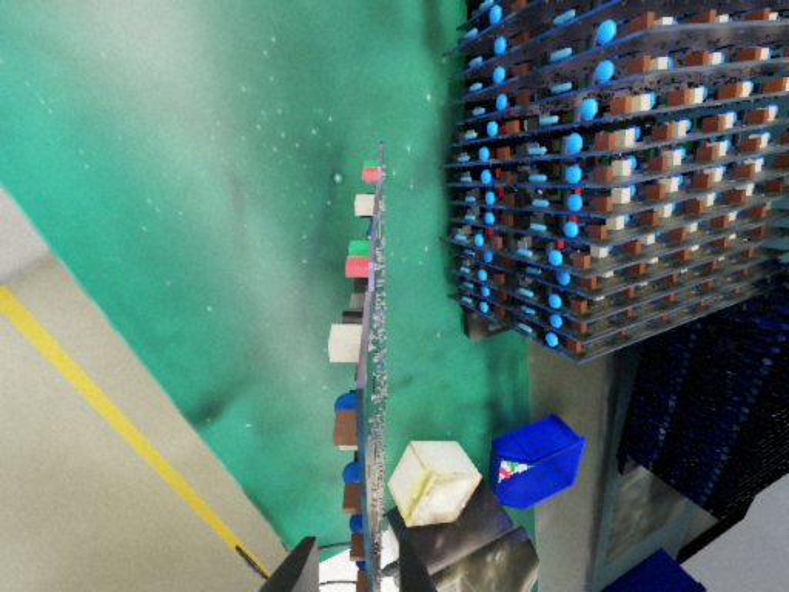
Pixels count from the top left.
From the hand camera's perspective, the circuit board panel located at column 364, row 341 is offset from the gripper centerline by 0.052 metres up.
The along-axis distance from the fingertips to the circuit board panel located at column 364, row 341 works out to 0.008 metres.
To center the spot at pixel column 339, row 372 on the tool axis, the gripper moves 0.048 metres to the left and 0.085 metres down.
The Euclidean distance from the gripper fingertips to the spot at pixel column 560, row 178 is 0.225 metres.
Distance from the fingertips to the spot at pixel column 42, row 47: 0.306 metres.
